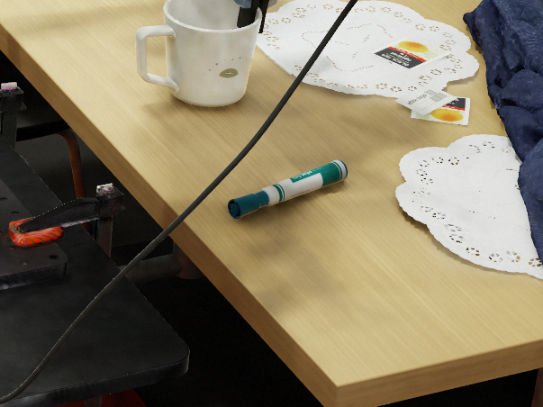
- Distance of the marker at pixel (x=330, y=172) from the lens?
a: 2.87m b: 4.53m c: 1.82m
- c
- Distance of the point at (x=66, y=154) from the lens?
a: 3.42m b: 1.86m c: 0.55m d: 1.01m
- a
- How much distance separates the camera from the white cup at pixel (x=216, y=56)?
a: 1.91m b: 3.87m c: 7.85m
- a
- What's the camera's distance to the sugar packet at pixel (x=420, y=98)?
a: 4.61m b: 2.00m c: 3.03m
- b
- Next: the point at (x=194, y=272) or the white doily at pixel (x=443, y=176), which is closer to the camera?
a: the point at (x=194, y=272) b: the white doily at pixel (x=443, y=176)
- b
